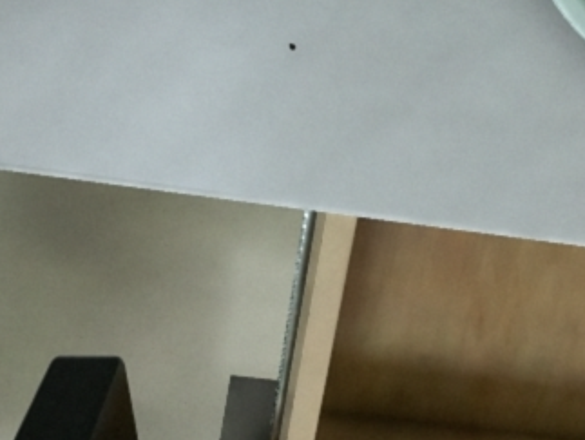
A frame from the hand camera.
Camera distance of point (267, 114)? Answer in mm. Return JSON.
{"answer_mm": 249}
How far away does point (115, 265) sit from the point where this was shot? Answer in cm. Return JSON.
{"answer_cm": 140}
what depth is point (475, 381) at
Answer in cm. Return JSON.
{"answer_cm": 53}
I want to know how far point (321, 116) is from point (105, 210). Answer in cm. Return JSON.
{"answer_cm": 113}
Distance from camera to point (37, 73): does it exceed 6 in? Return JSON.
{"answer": true}
